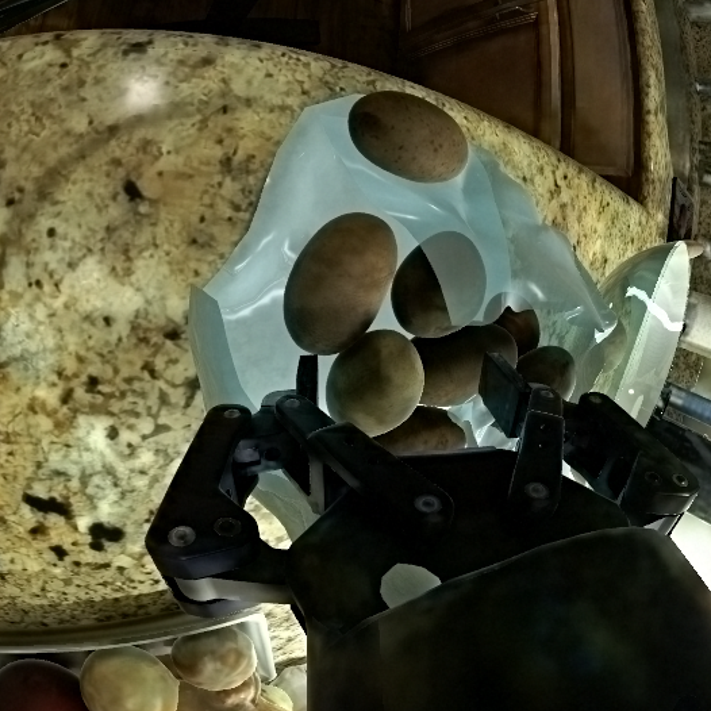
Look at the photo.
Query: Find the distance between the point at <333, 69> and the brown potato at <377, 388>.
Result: Approximately 16.2 cm.
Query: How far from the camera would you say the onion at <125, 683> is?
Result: Approximately 15.4 cm.
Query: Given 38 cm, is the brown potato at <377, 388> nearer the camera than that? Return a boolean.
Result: True
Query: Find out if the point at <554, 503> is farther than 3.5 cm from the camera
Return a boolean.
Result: True
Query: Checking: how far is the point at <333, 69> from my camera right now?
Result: Approximately 15.5 cm.
